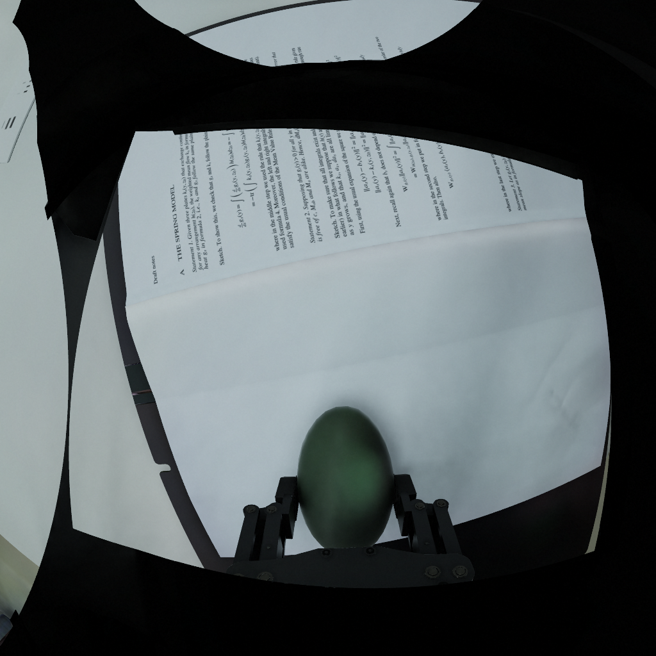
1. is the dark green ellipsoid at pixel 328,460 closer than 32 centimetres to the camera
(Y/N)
Y
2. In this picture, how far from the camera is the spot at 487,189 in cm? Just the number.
15.8
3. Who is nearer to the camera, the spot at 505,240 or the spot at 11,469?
spot at 505,240
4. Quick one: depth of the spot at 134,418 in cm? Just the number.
18.7
